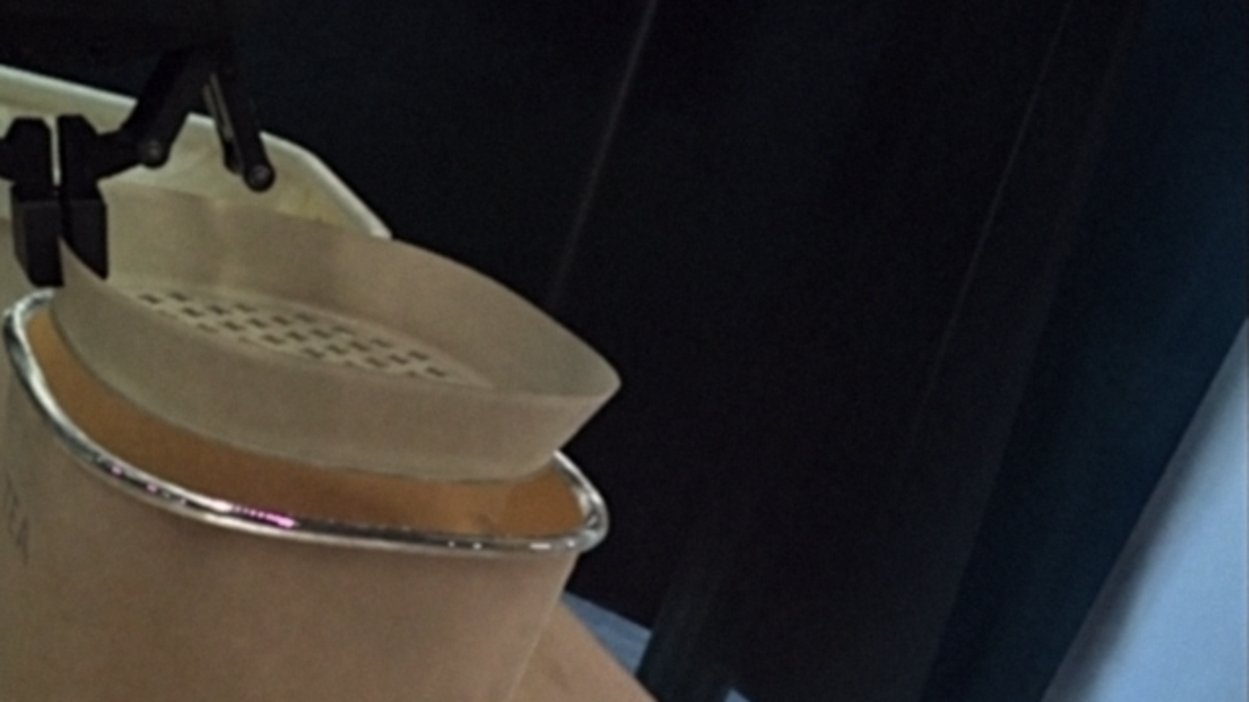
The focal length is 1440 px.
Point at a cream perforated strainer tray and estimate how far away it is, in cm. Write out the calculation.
Pixel: (430, 402)
Edges: (65, 281), (592, 413)
Size in pixels = √((592 - 65)² + (413 - 281)²) = 543 px
Actual size ≈ 11.7 cm
Distance from the camera = focal length × actual size / size in pixels = 1440 × 11.7 / 543 = 31.0 cm
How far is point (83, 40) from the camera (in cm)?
29.1
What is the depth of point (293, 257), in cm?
41.2
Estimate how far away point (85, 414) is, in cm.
40.7
